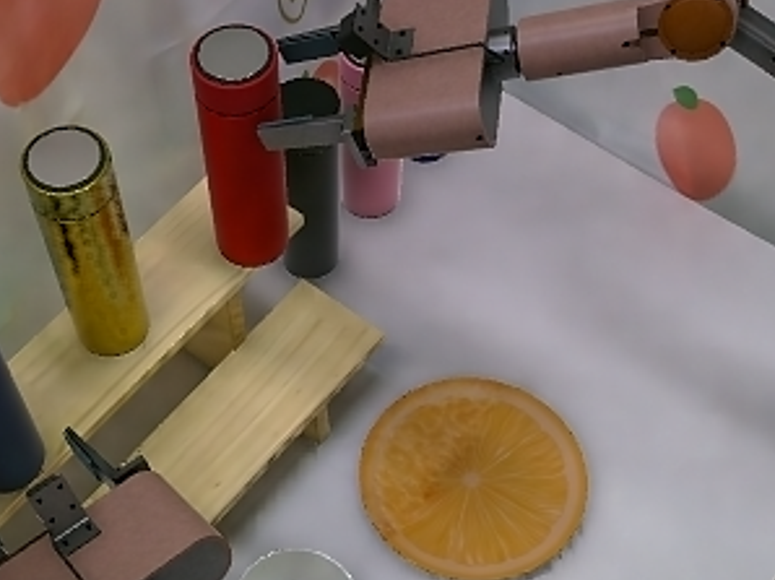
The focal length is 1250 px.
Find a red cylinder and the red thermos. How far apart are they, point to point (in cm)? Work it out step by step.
Red cylinder: pixel (224, 68), depth ≈ 90.0 cm
Red thermos: pixel (258, 178), depth ≈ 98.2 cm
Gap in the image plane ≈ 6.8 cm
Depth gap = 98.2 - 90.0 = 8.2 cm
Distance = √(gap in the image plane² + depth gap²) = √(6.8² + 8.2²) = 10.7 cm
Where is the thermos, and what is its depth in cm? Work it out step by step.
Pixel: (87, 287)
Edges: (60, 285), (137, 265)
Size in pixels = √((137 - 60)² + (285 - 265)²) = 80 px
True size ≈ 6.2 cm
Depth = focal length · true size / size in pixels = 1250 · 6.2 / 80 = 96.9 cm
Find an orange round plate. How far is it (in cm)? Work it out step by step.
Pixel: (498, 490)
Edges: (359, 479), (587, 479)
Size in pixels = 587 - 359 = 228 px
True size ≈ 20.8 cm
Depth = focal length · true size / size in pixels = 1250 · 20.8 / 228 = 114.0 cm
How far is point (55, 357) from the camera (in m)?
1.053
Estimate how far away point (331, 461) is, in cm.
118.5
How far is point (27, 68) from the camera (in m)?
0.940
